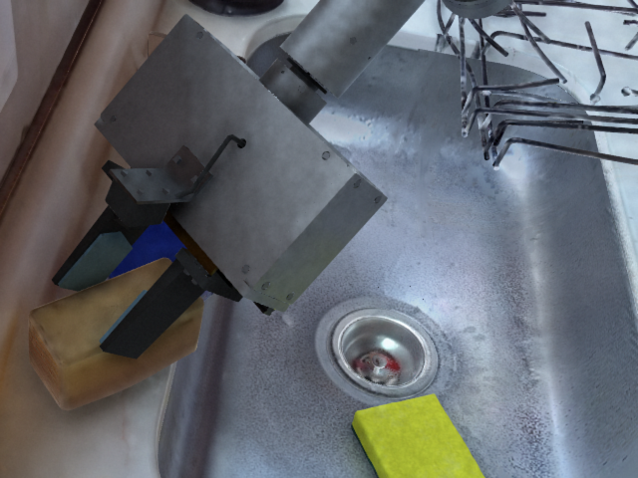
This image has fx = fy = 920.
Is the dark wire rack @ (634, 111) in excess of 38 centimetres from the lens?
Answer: yes
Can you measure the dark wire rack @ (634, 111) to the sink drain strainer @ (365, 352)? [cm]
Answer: around 31.5 centimetres
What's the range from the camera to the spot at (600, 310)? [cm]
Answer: around 76.7 centimetres
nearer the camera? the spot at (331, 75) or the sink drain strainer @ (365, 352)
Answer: the spot at (331, 75)
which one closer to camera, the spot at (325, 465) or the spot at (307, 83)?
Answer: the spot at (307, 83)
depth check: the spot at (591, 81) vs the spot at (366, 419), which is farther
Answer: the spot at (591, 81)
